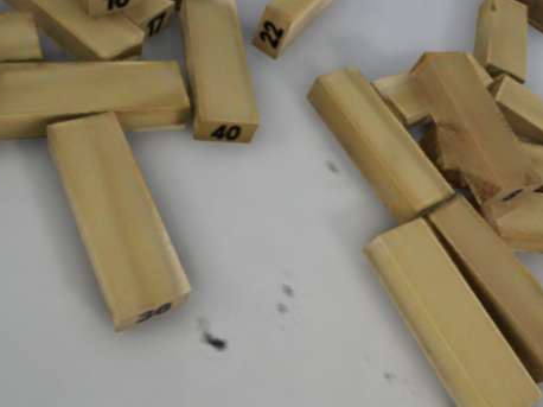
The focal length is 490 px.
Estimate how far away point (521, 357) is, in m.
0.129
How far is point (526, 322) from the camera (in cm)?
12.7
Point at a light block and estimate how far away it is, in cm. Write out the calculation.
Location: (112, 227)
Edges: (78, 230), (154, 202)
Apparent span = √((154 − 78)² + (230 − 202)²) = 81 px
Real span ≈ 1.8 cm
Distance = focal length × real span ÷ apparent span = 490 × 1.8 ÷ 81 = 10.9 cm
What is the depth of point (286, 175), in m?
0.140
